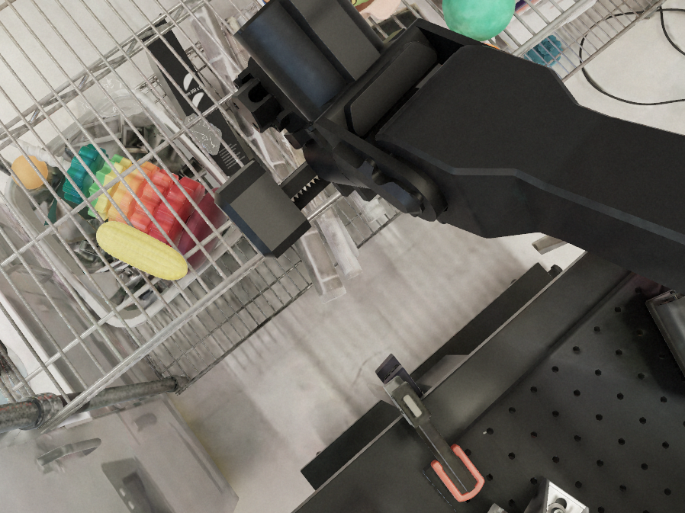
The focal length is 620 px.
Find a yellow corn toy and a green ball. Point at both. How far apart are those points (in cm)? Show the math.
Yellow corn toy: pixel (163, 258), depth ≈ 56.7 cm
Green ball: pixel (467, 6), depth ≈ 59.0 cm
Gap in the image plane ≈ 37.0 cm
Depth gap = 59.0 - 56.7 = 2.3 cm
Total distance = √(gap in the image plane² + depth gap²) = √(37.0² + 2.3²) = 37.1 cm
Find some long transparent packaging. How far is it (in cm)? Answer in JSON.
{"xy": [329, 286], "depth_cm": 111.8}
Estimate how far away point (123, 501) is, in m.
0.732
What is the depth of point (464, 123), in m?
0.250
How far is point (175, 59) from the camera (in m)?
1.135
